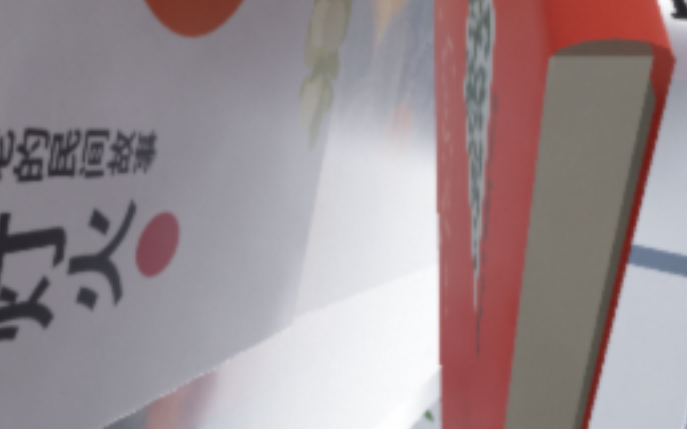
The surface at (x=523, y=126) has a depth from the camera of 4.5 centimeters.
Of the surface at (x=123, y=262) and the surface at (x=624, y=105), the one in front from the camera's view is the surface at (x=624, y=105).
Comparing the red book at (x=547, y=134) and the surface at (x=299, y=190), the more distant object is the surface at (x=299, y=190).
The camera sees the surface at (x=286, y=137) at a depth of 27.3 centimeters.
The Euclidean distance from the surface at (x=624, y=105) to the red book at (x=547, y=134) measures 0.3 centimeters.
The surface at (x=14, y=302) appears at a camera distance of 16.8 centimeters.
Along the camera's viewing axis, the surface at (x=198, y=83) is 21.4 centimeters out.
